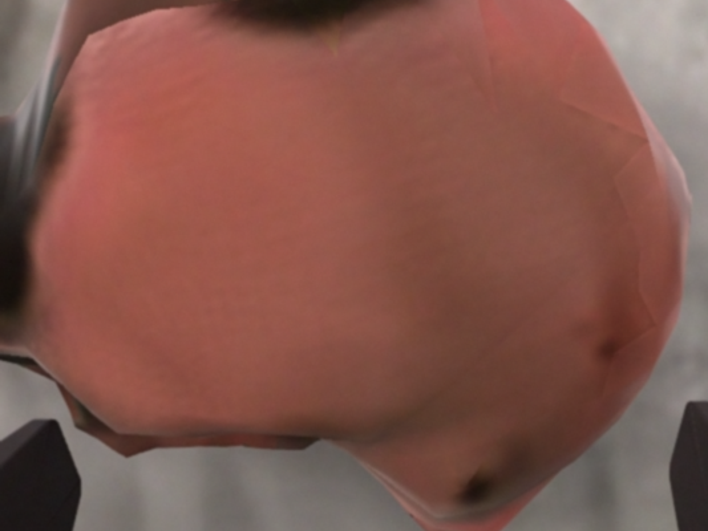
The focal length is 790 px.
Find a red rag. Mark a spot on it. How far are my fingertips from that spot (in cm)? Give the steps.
Where the fingertips would meet: at (372, 442), depth: about 10.4 cm
Red rag: at (351, 76), depth: about 8.7 cm
Forward = object depth - fingertip depth = 8.7 - 10.4 = -1.7 cm
Right of the fingertips: about -0.1 cm
Down from the fingertips: about -4.4 cm
Distance = sqrt(forward^2 + right^2 + down^2) = sqrt((-1.7)^2 + (-0.1)^2 + (-4.4)^2) = 4.7 cm
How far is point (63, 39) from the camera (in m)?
0.106
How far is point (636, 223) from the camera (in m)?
0.085
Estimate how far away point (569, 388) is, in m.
0.092
